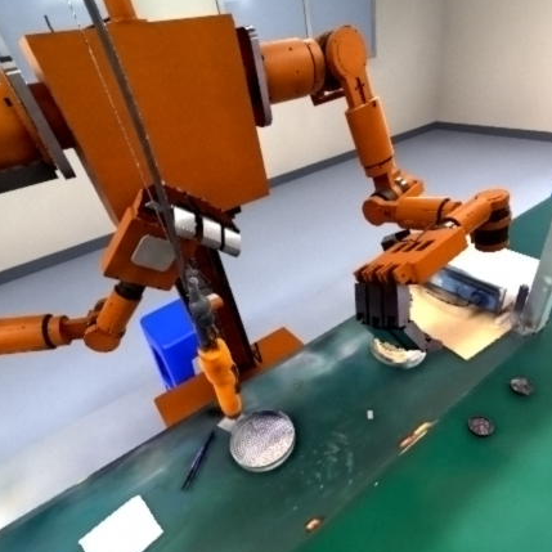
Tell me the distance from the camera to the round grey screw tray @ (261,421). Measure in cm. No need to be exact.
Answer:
63
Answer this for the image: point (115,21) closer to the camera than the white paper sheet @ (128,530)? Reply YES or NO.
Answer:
NO
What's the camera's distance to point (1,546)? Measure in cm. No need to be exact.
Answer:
55
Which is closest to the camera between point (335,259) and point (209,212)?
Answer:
point (209,212)
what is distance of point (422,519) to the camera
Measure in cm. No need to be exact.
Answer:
43
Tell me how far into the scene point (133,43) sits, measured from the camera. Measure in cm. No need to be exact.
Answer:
59
